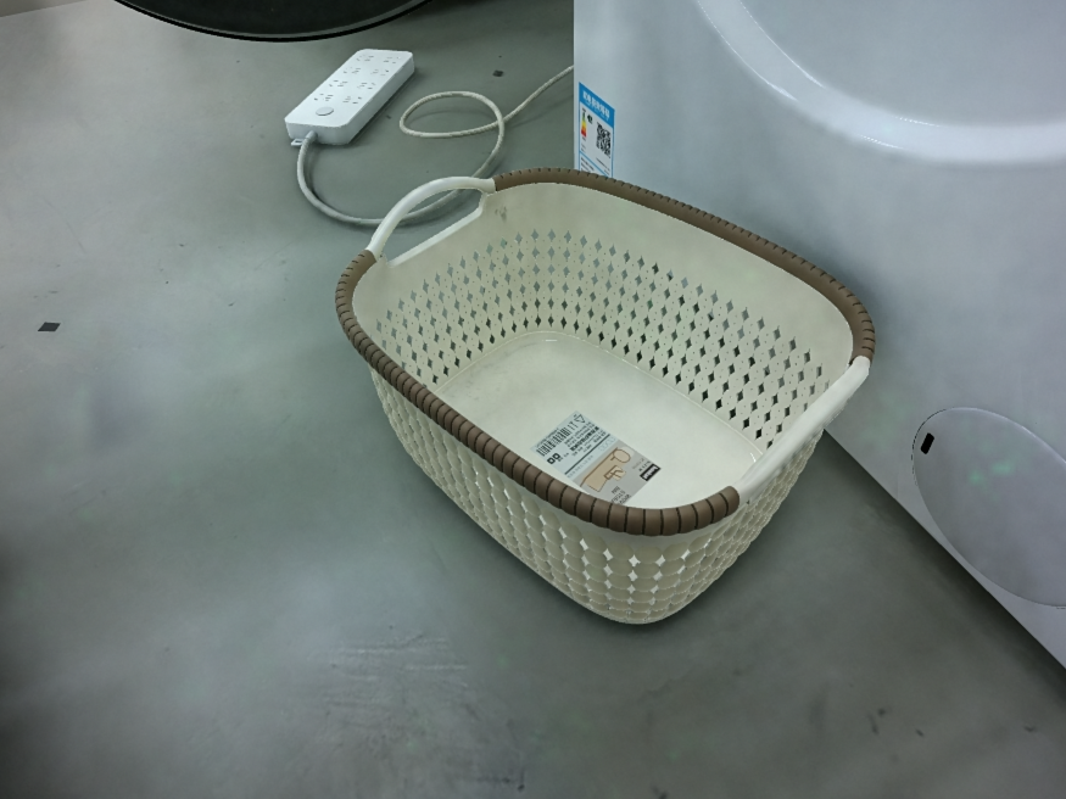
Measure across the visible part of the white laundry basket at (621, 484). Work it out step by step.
True size ≈ 25.2 cm
Edge pixels: (467, 513), (697, 208)
Size in pixels = √((697 - 467)² + (513 - 208)²) = 382 px
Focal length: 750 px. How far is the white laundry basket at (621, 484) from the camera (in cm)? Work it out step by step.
Depth = focal length × true size / size in pixels = 750 × 25.2 / 382 = 49.5 cm
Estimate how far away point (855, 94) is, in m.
0.426
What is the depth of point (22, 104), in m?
1.123
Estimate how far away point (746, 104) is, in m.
0.485
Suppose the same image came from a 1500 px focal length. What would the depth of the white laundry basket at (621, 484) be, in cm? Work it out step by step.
Depth = focal length × true size / size in pixels = 1500 × 25.2 / 382 = 99.0 cm
